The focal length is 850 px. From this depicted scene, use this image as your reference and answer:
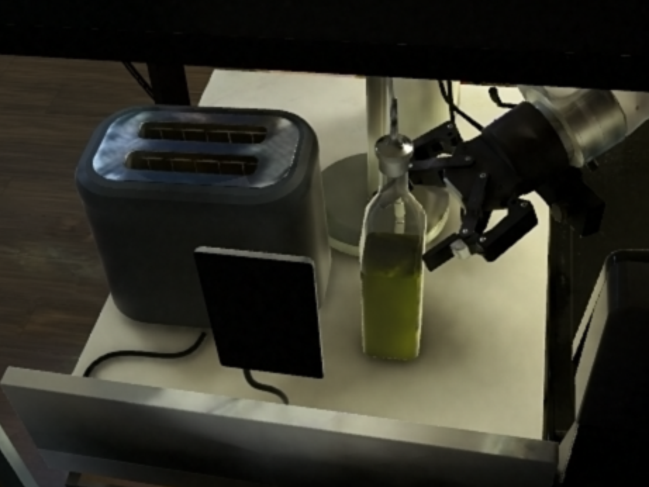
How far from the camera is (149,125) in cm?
87.1

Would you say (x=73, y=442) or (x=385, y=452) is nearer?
(x=385, y=452)

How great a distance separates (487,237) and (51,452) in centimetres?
46.8

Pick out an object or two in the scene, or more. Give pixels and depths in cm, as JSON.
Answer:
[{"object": "bottle pourer", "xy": [387, 151], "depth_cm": 70.2}, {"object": "glass oil bottle", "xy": [396, 285], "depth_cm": 79.0}]

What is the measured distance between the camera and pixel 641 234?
0.98 m

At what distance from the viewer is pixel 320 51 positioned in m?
0.41

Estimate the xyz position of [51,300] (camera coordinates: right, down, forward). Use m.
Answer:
(-0.710, 0.148, 2.186)

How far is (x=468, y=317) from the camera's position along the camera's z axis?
35.83 inches

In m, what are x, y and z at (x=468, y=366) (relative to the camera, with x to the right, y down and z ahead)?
(0.146, 0.125, 0.865)

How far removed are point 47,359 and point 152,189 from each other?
4.592ft

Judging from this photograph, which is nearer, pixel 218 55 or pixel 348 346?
pixel 218 55

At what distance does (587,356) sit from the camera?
63.4 centimetres

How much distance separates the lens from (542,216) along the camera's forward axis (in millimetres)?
1010

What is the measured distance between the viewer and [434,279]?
0.95 m

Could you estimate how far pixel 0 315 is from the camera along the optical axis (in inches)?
84.97

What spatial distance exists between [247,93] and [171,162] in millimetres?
402

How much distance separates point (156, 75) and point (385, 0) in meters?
1.85

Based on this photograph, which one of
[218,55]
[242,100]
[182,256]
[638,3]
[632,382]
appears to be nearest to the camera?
[638,3]
